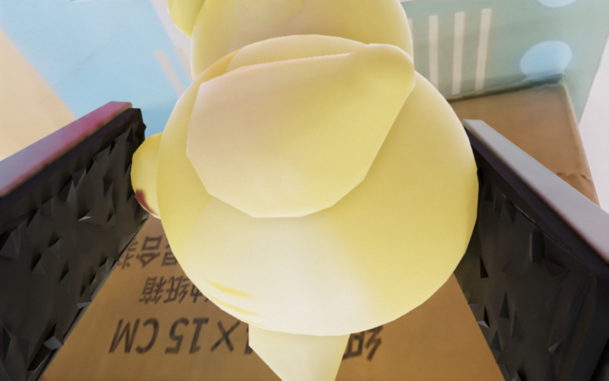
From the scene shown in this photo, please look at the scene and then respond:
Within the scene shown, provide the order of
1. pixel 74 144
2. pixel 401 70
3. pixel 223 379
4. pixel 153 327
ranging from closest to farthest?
pixel 401 70 < pixel 74 144 < pixel 223 379 < pixel 153 327

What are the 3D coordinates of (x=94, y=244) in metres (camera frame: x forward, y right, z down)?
(0.072, -0.031, 0.008)

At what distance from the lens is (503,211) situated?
6.3 centimetres

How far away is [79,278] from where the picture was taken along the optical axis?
0.222 feet

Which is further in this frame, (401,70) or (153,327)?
(153,327)

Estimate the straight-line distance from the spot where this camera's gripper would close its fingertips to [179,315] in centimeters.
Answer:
10.7

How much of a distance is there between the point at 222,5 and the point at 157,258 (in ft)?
0.431

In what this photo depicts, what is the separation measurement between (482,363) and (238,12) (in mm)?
111

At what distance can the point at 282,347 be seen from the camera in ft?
0.252

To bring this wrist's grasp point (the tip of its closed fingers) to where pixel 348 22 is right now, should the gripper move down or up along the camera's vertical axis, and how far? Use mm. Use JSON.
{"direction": "up", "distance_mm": 26}

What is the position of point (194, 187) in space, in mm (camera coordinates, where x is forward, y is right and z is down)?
(64, -14, 0)

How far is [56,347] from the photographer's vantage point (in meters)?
0.062

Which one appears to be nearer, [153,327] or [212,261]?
[212,261]

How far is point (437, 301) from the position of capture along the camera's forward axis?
151mm

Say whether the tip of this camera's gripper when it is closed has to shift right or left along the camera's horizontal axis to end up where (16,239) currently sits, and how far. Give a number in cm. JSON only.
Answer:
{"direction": "left", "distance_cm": 2.8}

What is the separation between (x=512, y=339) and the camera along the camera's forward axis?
60mm

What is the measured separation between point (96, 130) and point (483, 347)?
0.117m

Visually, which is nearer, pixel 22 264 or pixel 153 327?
pixel 22 264

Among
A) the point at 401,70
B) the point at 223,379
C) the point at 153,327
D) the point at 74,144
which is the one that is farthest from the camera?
the point at 153,327

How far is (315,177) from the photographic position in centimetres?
5.1

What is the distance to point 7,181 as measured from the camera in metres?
0.055

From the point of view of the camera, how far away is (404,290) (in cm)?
6.7

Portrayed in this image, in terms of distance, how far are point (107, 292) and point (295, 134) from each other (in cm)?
17.6

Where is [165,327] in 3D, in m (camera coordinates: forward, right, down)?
(0.179, -0.050, 0.050)

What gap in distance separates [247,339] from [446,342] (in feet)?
0.212

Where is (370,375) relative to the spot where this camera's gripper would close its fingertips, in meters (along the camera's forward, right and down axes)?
(0.049, 0.021, 0.058)
